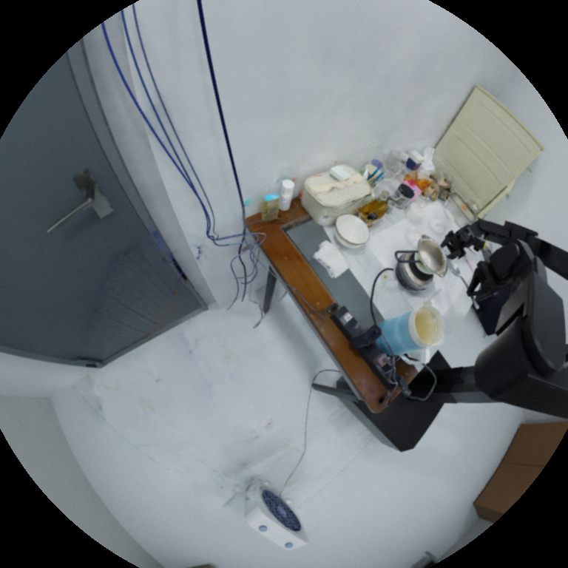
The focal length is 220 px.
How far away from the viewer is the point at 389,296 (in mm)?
618

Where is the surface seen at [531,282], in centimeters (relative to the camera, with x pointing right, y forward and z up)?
(34.0, 16.2, 0.2)

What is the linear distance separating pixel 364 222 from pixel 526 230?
694mm

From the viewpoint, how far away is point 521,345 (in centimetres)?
12.8

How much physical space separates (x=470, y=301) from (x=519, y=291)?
62.9 cm

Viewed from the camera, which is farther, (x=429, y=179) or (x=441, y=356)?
(x=441, y=356)

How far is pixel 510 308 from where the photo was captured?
198mm

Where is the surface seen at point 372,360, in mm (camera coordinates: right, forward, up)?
(223, 502, -193)

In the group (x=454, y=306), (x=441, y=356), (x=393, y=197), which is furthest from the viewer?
(x=441, y=356)

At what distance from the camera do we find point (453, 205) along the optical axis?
2.599 ft

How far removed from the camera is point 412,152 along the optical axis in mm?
797

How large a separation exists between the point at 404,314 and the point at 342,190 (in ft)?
1.28

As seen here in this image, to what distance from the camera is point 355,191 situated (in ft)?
1.98

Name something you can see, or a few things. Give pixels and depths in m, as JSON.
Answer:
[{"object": "blue water jug", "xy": [404, 340], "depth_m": 0.445}, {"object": "cream lidded container", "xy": [324, 194], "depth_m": 0.588}, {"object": "white bottle", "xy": [285, 201], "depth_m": 0.641}, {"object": "folded white napkin", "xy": [333, 265], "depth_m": 0.625}]

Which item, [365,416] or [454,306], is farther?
[365,416]

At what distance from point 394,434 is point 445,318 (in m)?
0.71

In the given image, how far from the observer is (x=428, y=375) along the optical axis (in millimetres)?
870

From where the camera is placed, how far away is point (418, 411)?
3.010 feet
